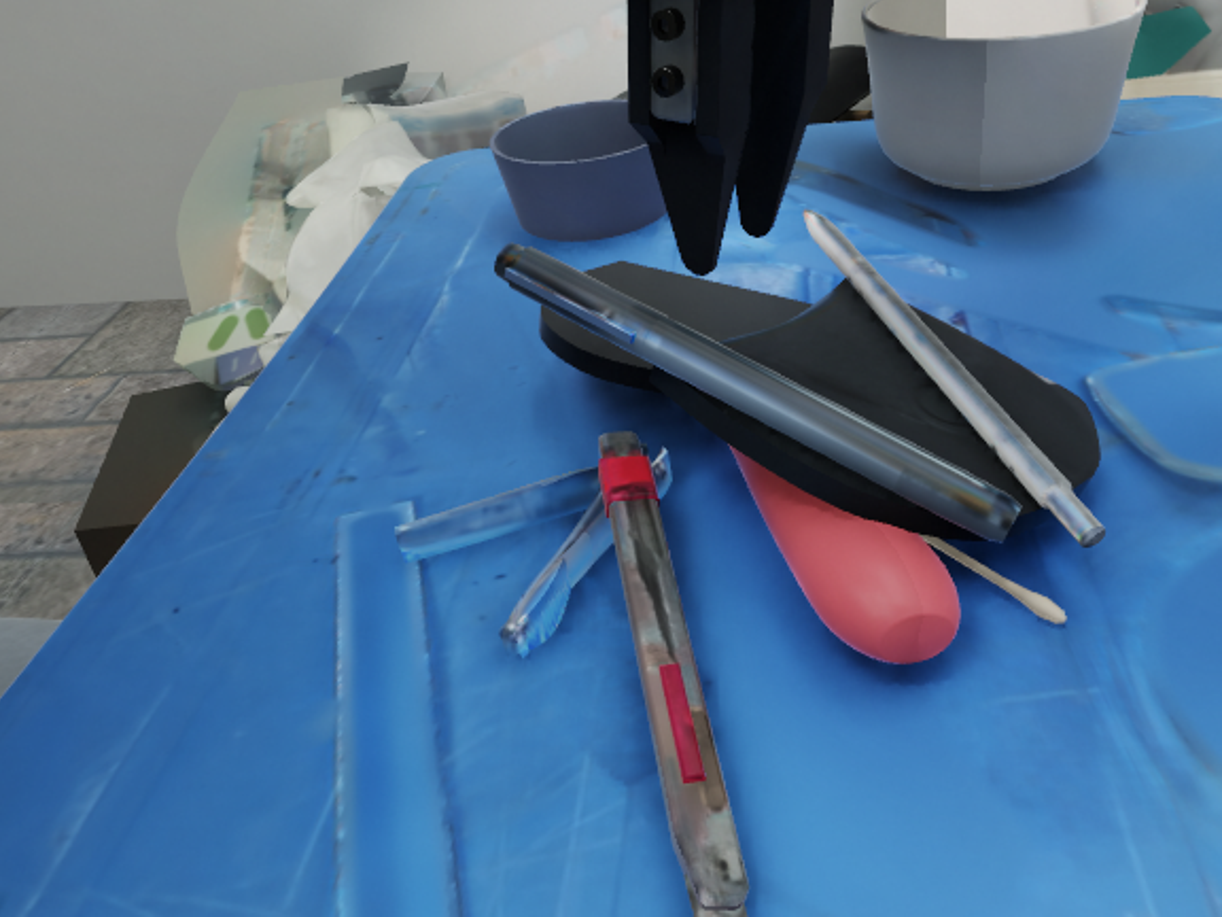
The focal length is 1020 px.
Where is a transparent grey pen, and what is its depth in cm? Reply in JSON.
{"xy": [940, 491], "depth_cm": 21.4}
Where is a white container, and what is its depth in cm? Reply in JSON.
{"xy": [1013, 100], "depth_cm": 38.2}
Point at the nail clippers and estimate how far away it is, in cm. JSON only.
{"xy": [582, 548], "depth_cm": 25.0}
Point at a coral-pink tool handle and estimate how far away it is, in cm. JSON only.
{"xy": [868, 599], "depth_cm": 20.5}
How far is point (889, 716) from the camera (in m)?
0.209
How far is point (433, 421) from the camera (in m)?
0.321
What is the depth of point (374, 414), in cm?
32.8
